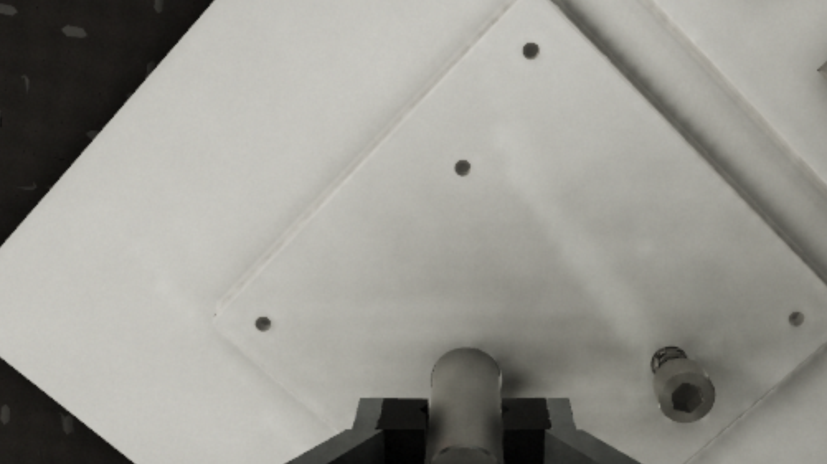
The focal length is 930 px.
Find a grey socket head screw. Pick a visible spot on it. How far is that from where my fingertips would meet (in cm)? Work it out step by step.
Where the fingertips would meet: at (465, 424), depth ≈ 20.5 cm
Grey socket head screw: at (684, 377), depth ≈ 20.7 cm
Ahead = object depth - fingertip depth = 20.7 - 20.5 = 0.2 cm
Right of the fingertips ≈ 4.9 cm
Down from the fingertips ≈ -1.0 cm
Total distance = sqrt(ahead^2 + right^2 + down^2) = sqrt(0.2^2 + 4.9^2 + (-1.0)^2) = 5.0 cm
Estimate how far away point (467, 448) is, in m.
0.181
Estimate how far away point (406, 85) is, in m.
0.216
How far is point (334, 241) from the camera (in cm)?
21.8
